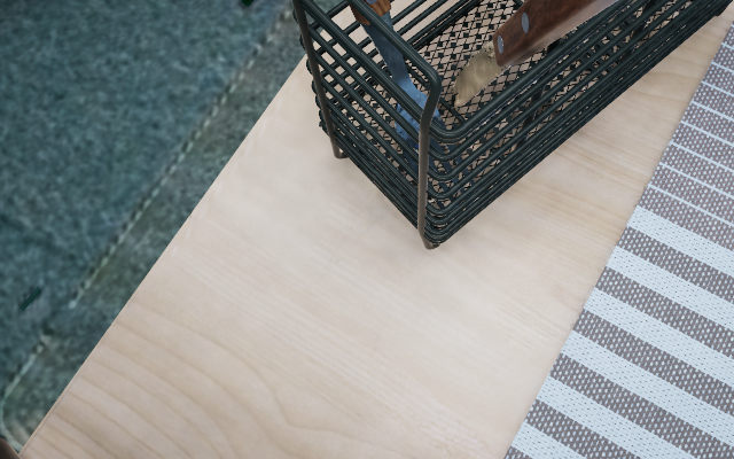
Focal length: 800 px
farther from lens, the black wire cutlery basket at (694, 14) or the knife at (522, 38): the black wire cutlery basket
depth of the point at (572, 173): 0.373 meters
the point at (80, 129) distance from lens: 1.178 meters
